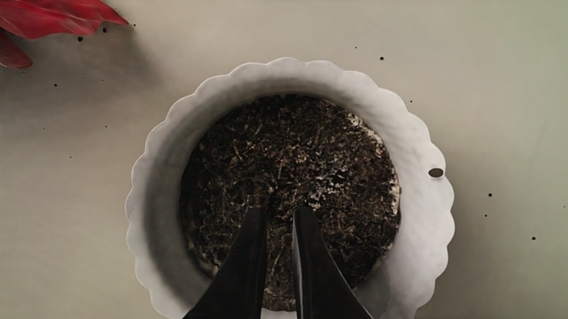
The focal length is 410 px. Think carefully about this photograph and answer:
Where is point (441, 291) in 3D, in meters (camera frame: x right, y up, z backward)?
(0.098, -0.082, -0.253)

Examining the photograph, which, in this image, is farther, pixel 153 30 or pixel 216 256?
pixel 153 30

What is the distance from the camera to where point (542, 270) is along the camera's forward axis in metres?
0.25

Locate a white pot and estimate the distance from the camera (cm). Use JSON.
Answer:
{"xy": [415, 168], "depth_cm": 16.1}

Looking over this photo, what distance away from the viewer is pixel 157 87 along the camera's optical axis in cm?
22.9

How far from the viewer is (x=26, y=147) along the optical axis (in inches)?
9.16

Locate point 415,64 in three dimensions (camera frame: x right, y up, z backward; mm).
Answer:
(74, 54, -229)

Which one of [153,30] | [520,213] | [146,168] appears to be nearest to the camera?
[146,168]

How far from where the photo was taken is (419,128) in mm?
149

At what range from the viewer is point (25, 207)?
239mm

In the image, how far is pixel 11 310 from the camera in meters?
0.25

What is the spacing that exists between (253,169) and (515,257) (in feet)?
0.58

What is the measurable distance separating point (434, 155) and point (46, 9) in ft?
0.59

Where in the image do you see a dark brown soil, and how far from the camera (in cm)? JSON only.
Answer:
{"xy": [255, 107], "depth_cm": 17.8}

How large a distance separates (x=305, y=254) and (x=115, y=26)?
0.17 meters

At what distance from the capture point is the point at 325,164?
182 millimetres

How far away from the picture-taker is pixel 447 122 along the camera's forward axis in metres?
0.23

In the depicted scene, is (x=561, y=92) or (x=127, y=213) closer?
(x=127, y=213)

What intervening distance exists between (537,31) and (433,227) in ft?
0.48
